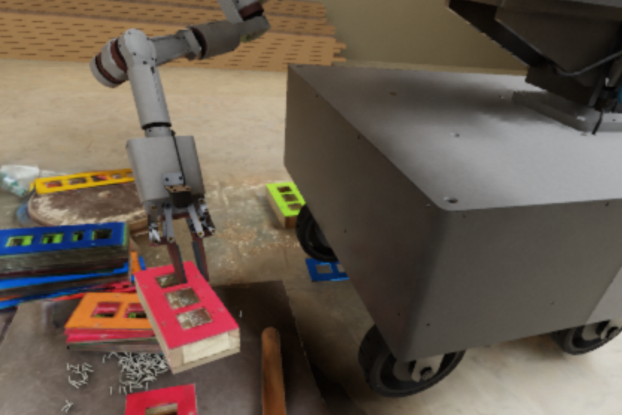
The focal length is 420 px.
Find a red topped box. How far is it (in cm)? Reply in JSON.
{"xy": [184, 324], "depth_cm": 54.6}
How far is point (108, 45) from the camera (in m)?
0.567
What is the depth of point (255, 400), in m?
0.594
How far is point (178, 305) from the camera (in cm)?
58.1
